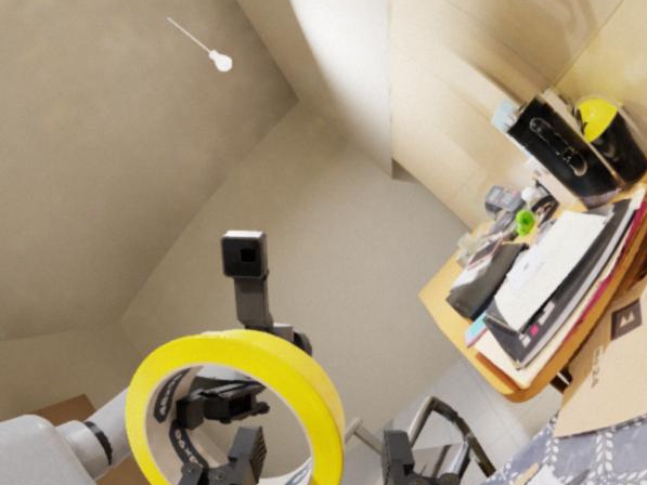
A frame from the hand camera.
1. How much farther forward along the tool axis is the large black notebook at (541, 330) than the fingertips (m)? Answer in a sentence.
To be level with the large black notebook at (541, 330), the gripper must still advance 0.238 m.
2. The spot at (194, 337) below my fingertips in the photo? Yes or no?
No.
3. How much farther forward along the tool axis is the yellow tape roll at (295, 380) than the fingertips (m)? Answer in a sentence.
To be level with the yellow tape roll at (295, 380), the gripper must still advance 0.017 m.
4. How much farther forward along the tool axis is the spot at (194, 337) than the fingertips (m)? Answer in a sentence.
To be level with the spot at (194, 337), the gripper must still advance 0.024 m.
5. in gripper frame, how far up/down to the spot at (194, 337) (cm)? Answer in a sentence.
The up/down offset of the spot at (194, 337) from the tool axis, in the tool frame, is 3.2 cm up.
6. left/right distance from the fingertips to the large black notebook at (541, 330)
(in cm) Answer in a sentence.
I need to move sideways to line up with the large black notebook at (541, 330), and the move is 27.0 cm right.
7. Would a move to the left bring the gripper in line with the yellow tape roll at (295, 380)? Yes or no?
Yes
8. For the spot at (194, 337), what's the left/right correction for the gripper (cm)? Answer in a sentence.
The arm's lateral step to align the jaws with the spot at (194, 337) is 5.6 cm left.
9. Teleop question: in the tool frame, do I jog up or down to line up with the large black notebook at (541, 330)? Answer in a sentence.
To aim directly at the large black notebook at (541, 330), the end effector must shift, in its own frame, down.
